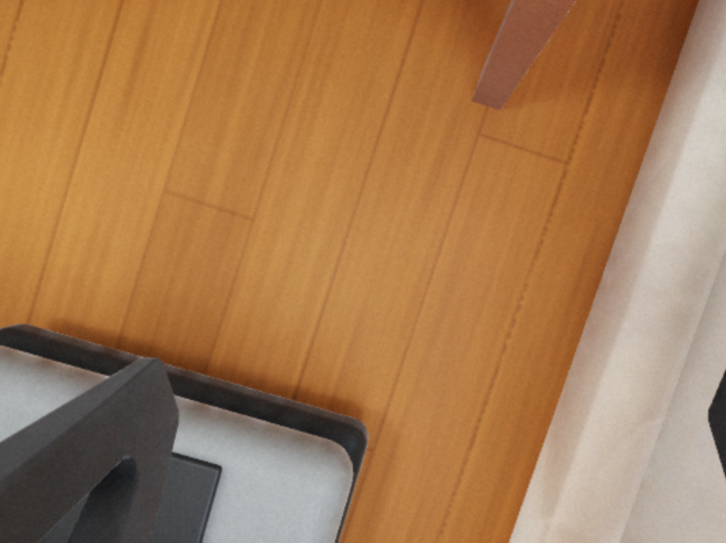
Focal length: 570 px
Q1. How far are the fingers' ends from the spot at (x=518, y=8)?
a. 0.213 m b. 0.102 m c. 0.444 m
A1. c

